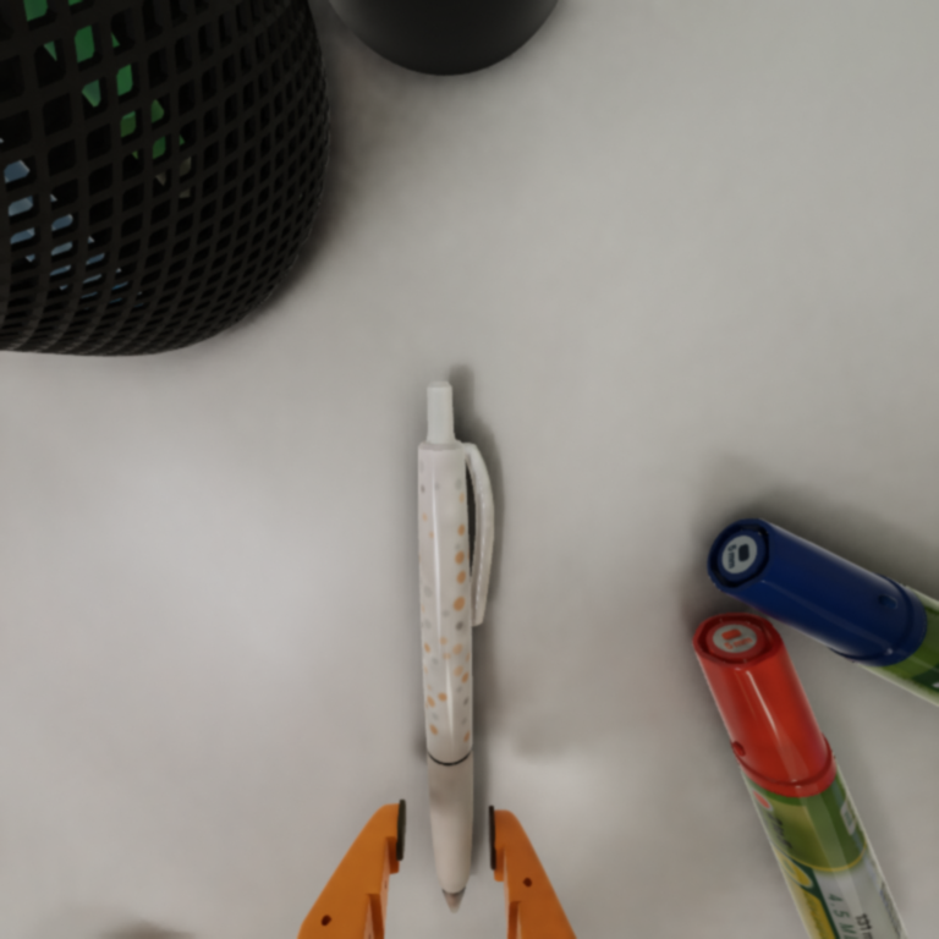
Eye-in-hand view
the surface at (466,108) offset from gripper (L/R) (m): 0.007 right
the surface at (597,139) left/right from fingers (m): 0.032 right
distance from fingertips to the surface at (891,102) (m): 0.175
